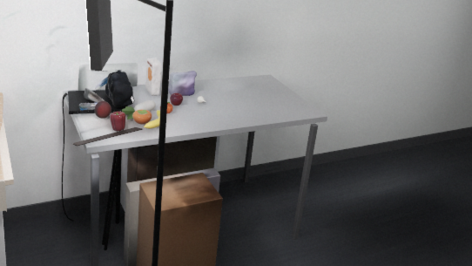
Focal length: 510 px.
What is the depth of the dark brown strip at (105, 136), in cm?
223.5
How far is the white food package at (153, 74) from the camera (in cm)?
260.4
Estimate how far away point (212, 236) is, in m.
2.31
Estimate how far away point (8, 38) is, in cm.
236.5
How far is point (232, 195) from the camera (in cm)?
314.0
